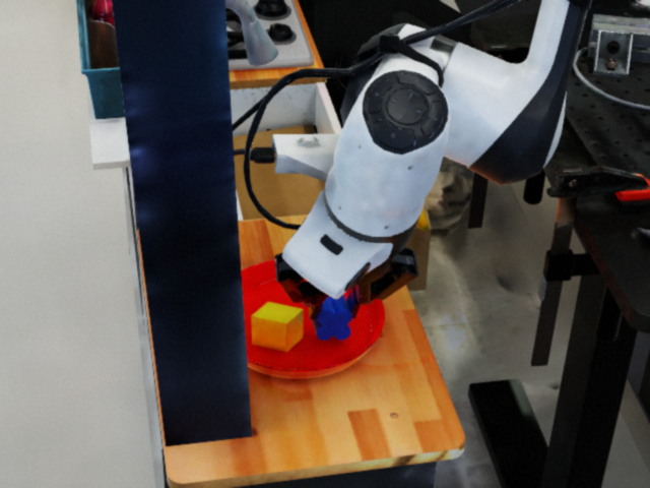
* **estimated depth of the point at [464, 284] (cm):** 228
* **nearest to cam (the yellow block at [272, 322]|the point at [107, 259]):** yellow block at [272, 322]
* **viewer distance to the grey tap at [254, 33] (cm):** 149
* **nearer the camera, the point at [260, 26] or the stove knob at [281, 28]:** point at [260, 26]
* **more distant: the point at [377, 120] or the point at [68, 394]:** point at [68, 394]
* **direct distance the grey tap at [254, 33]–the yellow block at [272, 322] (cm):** 40
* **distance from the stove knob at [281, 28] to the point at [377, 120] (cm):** 85
